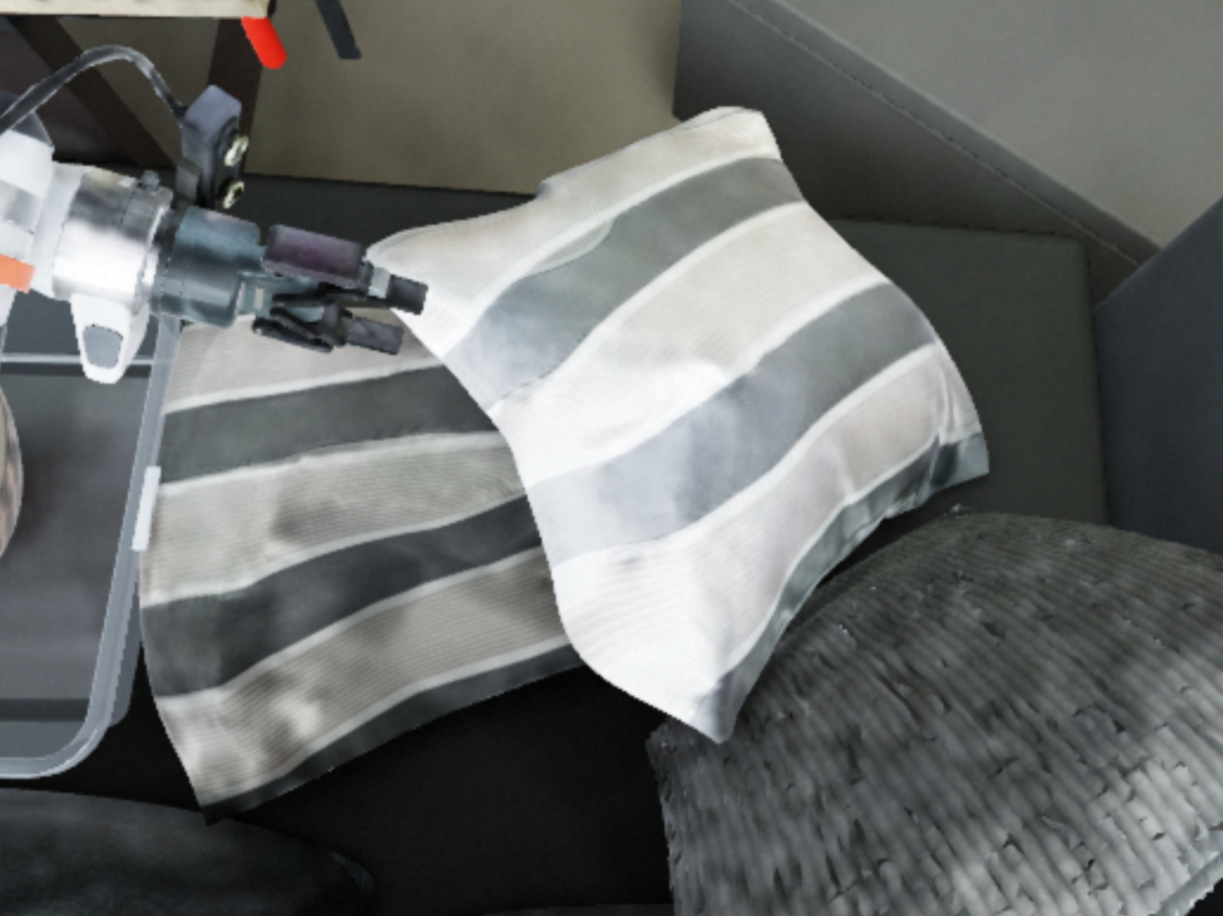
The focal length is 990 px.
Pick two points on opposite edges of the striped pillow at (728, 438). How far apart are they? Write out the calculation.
True span ≈ 38.8 cm
Endpoints: (580, 165), (811, 592)
Span in pixels = sqrt((811 - 580)^2 + (592 - 165)^2) = 485 px
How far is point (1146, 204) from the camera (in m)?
1.142
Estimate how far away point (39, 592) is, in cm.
89.1
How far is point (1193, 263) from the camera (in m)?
0.865
